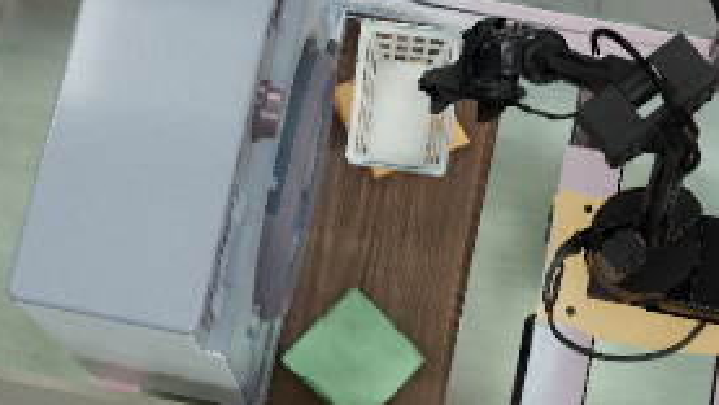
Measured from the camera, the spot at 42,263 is 1.34 m away.
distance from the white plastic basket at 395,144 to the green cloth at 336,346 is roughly 0.21 m
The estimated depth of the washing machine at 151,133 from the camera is 1.37 m.
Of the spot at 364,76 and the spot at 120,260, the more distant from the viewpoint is the spot at 364,76.
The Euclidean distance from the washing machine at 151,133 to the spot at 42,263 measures 0.12 m.
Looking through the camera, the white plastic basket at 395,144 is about 1.85 m away.
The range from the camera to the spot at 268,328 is 1.78 m.
